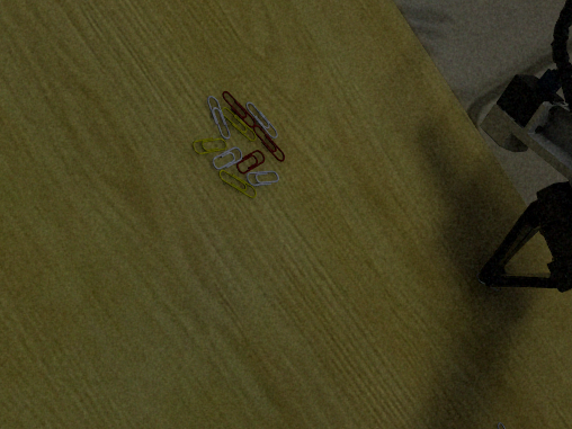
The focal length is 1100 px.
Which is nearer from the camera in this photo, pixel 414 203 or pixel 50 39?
pixel 50 39

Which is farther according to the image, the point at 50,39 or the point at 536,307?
the point at 536,307

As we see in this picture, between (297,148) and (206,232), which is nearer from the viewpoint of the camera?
(206,232)

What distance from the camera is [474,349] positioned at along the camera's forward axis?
29.23 inches

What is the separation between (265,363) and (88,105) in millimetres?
166

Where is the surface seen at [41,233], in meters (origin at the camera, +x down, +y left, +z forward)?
(0.009, 0.116, 0.523)

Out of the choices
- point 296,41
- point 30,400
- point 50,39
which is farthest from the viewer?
point 296,41

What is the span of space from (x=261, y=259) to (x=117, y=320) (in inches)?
4.64

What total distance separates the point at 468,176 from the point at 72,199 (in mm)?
379

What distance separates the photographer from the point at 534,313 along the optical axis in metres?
0.818

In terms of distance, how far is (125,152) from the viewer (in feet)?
1.921

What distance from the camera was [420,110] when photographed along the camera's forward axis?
32.44 inches

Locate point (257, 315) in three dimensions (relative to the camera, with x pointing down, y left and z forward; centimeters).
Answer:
(5.6, 1.6, 60.5)

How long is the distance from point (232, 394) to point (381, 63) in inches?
13.11

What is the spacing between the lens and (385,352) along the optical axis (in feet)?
2.205

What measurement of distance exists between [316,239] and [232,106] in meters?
0.095

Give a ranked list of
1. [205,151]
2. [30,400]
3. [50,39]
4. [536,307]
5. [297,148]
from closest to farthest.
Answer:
1. [30,400]
2. [50,39]
3. [205,151]
4. [297,148]
5. [536,307]

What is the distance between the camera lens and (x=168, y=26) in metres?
0.655

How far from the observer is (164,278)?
56.8 cm

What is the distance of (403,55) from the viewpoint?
84.1 cm

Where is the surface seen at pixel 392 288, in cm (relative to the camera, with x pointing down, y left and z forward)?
(4.8, -6.8, 70.5)

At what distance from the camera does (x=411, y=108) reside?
0.816 meters

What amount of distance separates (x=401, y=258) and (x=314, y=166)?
0.285ft
